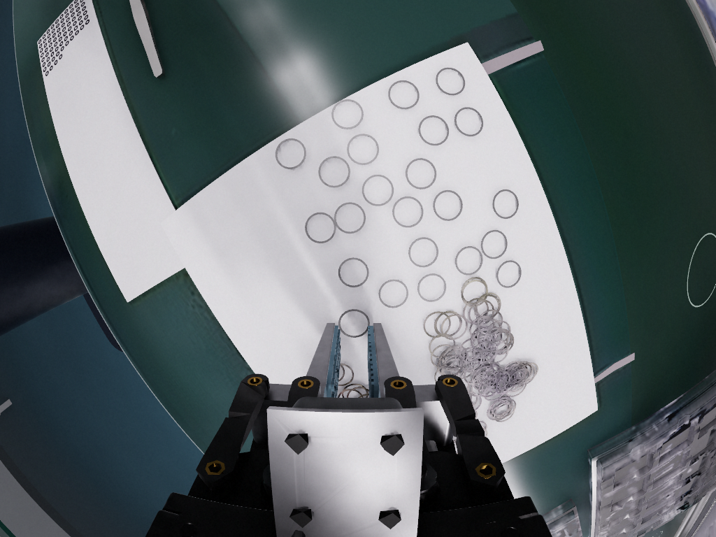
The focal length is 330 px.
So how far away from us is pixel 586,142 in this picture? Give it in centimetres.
17.3 centimetres
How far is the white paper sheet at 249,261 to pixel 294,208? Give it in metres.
0.043 metres
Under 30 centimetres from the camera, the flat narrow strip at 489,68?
yep
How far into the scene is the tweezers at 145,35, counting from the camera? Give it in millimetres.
150 millimetres
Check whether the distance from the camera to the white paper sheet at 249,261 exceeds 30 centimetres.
nope
